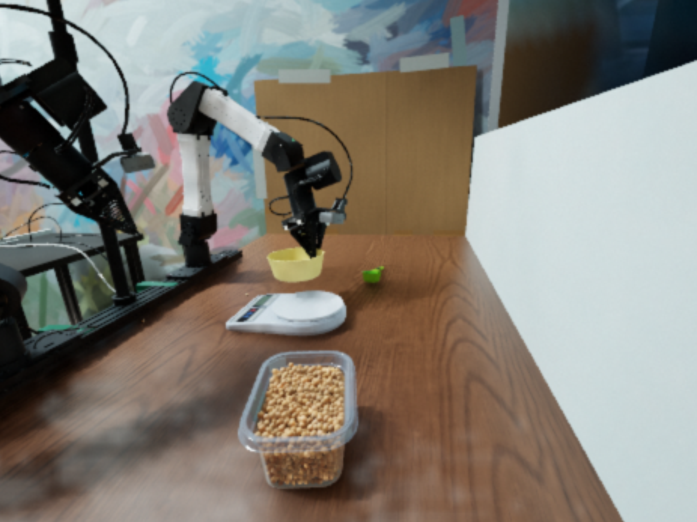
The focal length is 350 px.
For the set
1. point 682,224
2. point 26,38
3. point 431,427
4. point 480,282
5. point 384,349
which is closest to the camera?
point 682,224

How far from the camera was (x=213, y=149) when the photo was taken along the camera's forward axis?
1494 millimetres

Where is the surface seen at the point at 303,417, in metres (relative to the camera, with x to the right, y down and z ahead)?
(-0.047, 0.164, 0.365)

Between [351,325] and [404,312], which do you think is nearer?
[351,325]

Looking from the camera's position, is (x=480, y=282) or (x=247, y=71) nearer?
(x=480, y=282)

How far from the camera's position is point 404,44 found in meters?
1.26

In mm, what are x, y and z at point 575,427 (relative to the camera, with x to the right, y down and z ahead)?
(263, 194, 403)

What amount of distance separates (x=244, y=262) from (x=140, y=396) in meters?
0.65

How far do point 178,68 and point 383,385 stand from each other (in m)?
1.50

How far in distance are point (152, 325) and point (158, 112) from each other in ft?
3.78

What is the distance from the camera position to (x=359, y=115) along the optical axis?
4.399 ft

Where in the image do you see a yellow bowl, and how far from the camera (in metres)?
(295,267), 0.705 metres

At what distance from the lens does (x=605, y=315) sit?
354mm

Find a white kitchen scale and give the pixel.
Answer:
(300,321)

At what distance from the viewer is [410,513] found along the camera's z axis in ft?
1.05

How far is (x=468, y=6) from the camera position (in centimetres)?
119.6

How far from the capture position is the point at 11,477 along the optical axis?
1.220 ft

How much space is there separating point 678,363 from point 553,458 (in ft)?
0.59

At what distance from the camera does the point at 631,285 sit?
1.036 feet
